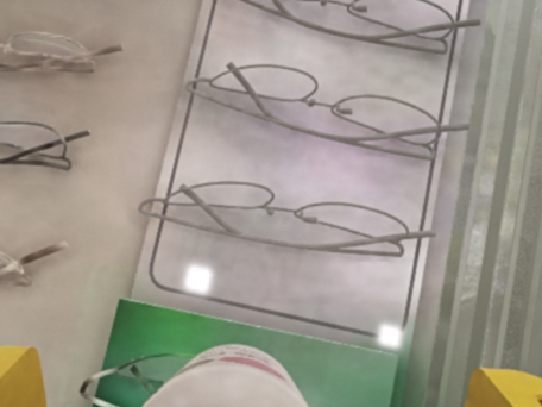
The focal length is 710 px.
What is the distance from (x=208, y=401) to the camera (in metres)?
0.09

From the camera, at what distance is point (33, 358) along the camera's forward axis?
0.09 meters

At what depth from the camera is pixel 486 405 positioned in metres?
0.09

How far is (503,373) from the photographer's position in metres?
0.09

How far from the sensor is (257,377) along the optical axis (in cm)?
9.3

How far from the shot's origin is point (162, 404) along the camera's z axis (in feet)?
0.29

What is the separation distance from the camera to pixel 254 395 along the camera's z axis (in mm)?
89

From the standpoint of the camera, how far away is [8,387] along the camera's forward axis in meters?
0.09
